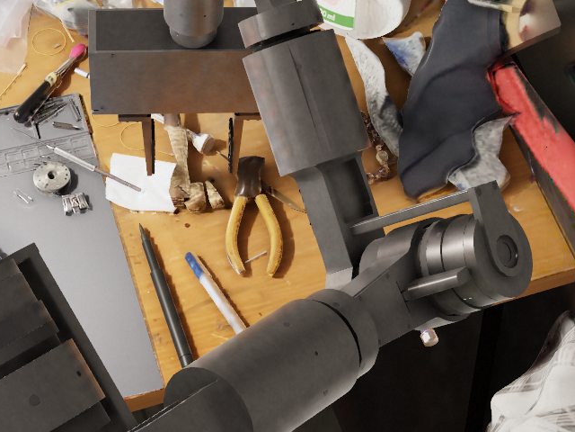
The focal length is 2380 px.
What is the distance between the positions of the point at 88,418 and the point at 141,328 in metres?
0.57

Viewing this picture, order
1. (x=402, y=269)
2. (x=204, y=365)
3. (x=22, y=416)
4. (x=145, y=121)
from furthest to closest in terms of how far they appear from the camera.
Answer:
(x=145, y=121) > (x=402, y=269) > (x=204, y=365) > (x=22, y=416)

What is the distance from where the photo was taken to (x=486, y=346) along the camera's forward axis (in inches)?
89.66

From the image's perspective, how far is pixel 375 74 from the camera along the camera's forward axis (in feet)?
6.87

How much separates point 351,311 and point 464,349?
0.72m

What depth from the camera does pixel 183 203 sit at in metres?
2.04

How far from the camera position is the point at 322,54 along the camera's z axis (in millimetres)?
1736

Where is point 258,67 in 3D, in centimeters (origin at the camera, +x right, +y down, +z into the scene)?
(-2.1, -10.9, 174.0)

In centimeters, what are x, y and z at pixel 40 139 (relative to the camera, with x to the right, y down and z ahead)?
(-21.6, -6.7, 208.6)

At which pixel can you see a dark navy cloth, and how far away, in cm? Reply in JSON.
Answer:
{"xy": [450, 57], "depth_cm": 208.5}

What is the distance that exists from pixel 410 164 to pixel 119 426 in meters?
0.65

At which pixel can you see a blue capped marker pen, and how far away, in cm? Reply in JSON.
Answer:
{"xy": [204, 280], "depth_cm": 199.8}

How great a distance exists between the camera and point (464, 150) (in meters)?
2.05

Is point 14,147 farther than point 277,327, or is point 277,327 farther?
point 14,147

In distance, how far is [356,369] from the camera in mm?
1598

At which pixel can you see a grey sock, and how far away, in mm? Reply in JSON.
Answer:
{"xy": [391, 120], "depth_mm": 2083}

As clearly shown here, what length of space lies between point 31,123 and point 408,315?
544mm

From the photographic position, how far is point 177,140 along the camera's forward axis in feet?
6.77

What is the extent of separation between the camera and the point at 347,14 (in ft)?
6.99

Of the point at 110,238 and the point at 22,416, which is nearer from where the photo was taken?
the point at 22,416
